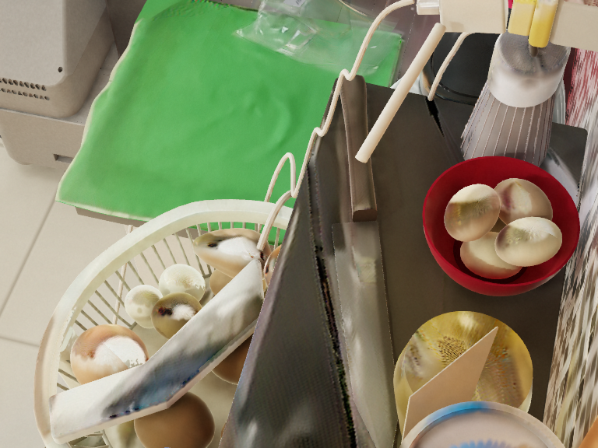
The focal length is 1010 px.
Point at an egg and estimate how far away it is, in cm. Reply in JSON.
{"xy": [477, 220], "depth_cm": 79.9}
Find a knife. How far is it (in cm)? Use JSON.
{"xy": [376, 403], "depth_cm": 79.8}
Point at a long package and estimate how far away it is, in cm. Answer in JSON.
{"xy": [111, 400], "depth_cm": 88.9}
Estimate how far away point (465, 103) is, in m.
1.006
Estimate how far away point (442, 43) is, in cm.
106.4
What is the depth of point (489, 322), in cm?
71.1
